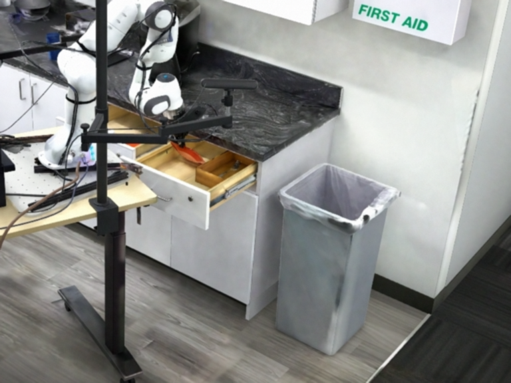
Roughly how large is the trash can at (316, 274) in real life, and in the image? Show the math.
Actual size ≈ 77.2 cm
Edges: (298, 339), (346, 169)
Size in pixels = √((346 - 298)² + (339 - 169)²) = 177 px
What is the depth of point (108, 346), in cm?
343.2
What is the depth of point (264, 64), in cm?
394.9
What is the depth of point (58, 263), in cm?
409.2
